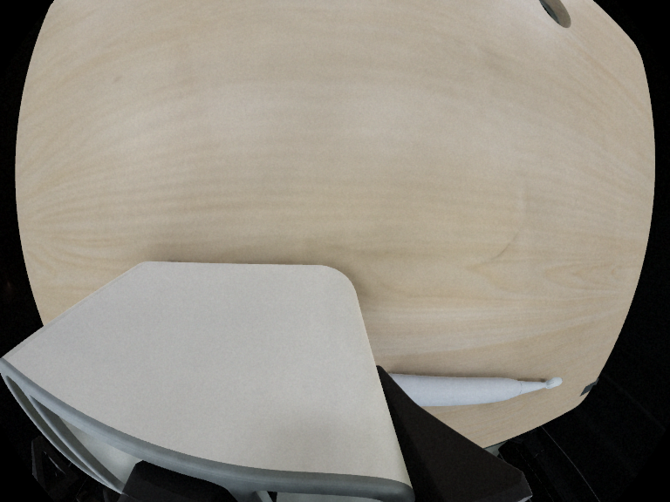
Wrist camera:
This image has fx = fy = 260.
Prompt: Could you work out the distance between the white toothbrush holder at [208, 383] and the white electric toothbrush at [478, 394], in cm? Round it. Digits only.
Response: 21

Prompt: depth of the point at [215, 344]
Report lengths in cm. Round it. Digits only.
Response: 7

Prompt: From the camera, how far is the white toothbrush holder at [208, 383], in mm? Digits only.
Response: 50

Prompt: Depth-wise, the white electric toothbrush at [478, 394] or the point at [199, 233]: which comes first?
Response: point at [199, 233]

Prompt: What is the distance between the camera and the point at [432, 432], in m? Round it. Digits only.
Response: 0.05

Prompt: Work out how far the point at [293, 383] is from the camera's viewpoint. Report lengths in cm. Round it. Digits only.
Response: 5

